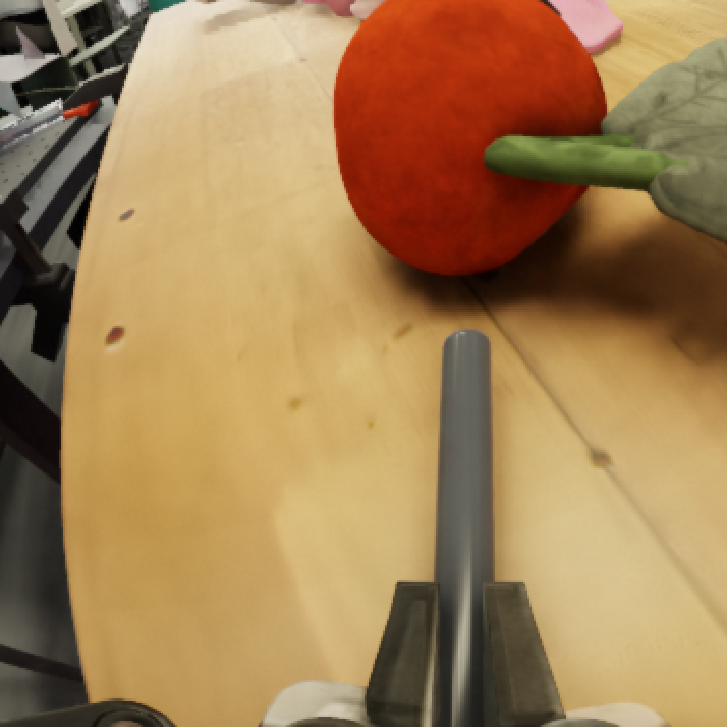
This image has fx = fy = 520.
If I'm looking through this camera, how far away is the radish at column 453, row 168?
A) 21.1 cm
B) 10.9 cm
C) 77.9 cm
D) 40.5 cm
Answer:
B) 10.9 cm
How much greater is the camera distance to the point at column 579, row 339 than to the point at column 453, row 465?
A) 3.6 cm
B) 6.2 cm
C) 2.0 cm
D) 11.0 cm
Answer:
A) 3.6 cm
Please report the distance between the lens and the point at column 243, row 367.
A) 8.7 cm
B) 2.8 cm
C) 4.9 cm
D) 15.5 cm
Answer:
D) 15.5 cm
Which is farther out, the point at column 465, row 106 or the point at column 190, row 245?
A) the point at column 190, row 245
B) the point at column 465, row 106
Answer:
A) the point at column 190, row 245
distance from the point at column 190, row 245 to the radish at column 453, row 168?
A) 19.2 cm
B) 29.1 cm
C) 12.7 cm
Answer:
C) 12.7 cm
